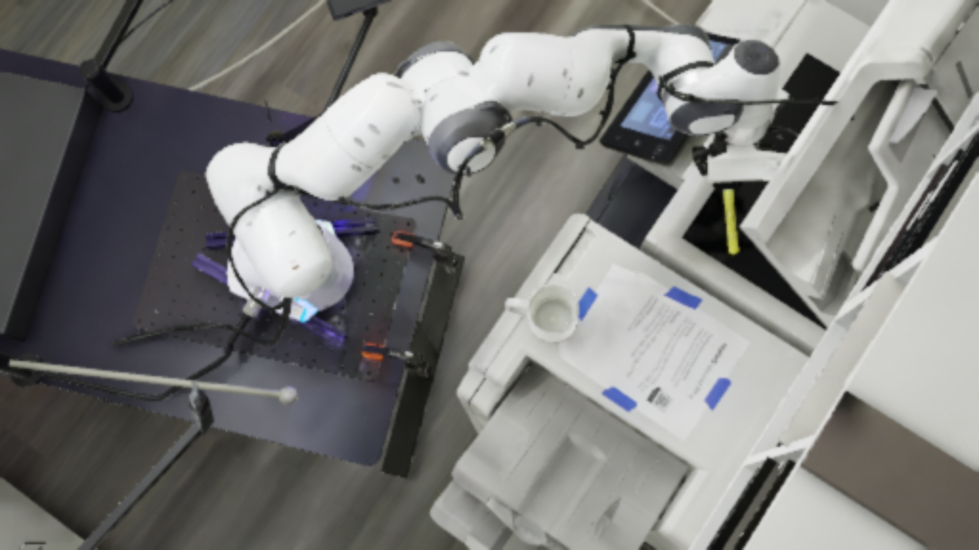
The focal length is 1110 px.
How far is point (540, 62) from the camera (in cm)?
152.7
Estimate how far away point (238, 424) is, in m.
1.968
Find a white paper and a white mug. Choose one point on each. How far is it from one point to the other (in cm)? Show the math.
White paper: pixel (658, 377), depth ≈ 197.6 cm
White mug: pixel (547, 306), depth ≈ 199.4 cm
Difference across the image ≈ 23.3 cm
Depth difference = 199.4 - 197.6 = 1.8 cm
Total distance = √(difference across the image² + depth difference²) = √(23.3² + 1.8²) = 23.4 cm
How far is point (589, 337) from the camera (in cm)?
199.9
